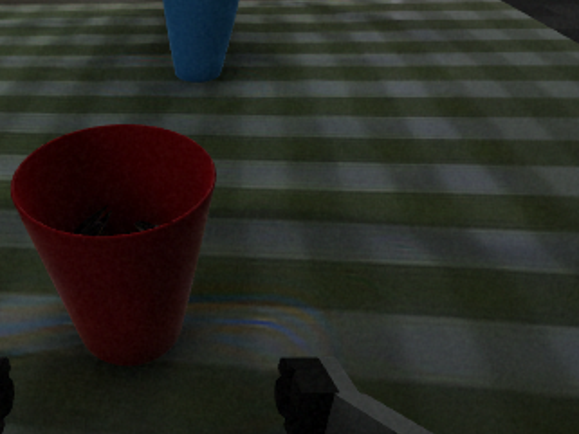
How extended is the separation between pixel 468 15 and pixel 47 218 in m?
0.59

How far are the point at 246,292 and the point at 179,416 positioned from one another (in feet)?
0.24

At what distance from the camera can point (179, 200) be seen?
0.17m

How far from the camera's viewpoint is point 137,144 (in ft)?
0.52

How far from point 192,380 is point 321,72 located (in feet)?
1.13

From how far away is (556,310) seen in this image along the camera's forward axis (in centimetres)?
23.9

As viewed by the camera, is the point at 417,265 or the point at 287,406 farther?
the point at 417,265

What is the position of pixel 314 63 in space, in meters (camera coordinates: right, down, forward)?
(0.008, -0.140, 0.460)

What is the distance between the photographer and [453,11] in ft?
2.06

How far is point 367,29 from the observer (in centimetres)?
55.6

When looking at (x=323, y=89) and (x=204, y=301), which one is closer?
(x=204, y=301)

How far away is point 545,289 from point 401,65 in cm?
28.2

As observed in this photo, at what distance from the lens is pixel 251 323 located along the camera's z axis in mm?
194

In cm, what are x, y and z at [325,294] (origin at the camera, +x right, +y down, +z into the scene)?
(1.1, 4.0, 21.8)

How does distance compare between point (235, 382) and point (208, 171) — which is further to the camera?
point (235, 382)

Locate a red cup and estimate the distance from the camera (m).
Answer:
(130,170), 0.164 m

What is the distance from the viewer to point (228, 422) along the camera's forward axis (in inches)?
6.08

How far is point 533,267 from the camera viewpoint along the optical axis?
0.859 feet

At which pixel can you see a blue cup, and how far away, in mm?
[197,18], 358 mm
